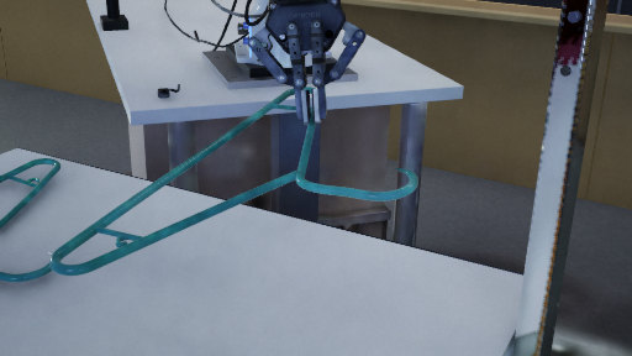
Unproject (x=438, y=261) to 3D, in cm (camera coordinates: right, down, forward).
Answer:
(12.9, 8.7, 78.4)

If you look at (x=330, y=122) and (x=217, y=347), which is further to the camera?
(x=330, y=122)

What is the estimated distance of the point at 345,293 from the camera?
721 millimetres

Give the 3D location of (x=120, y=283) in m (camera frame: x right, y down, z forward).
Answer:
(-0.191, 0.103, 0.731)

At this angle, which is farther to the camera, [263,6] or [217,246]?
[263,6]

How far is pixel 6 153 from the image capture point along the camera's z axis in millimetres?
1053

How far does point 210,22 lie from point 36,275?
49.86 inches

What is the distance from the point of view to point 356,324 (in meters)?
0.67

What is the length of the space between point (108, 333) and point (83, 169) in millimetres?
400

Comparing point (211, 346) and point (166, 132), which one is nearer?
point (211, 346)

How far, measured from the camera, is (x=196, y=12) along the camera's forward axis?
2.01 meters

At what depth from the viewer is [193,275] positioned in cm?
74.9

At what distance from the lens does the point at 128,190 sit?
94.0 cm

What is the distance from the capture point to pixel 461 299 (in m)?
0.71

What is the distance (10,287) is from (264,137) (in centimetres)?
90.2

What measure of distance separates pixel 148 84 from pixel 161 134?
17.1cm

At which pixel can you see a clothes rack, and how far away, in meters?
[588, 36], 0.534 meters

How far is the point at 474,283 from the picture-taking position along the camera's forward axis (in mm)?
743

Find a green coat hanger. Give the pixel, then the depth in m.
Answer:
[58, 266], 0.566 m
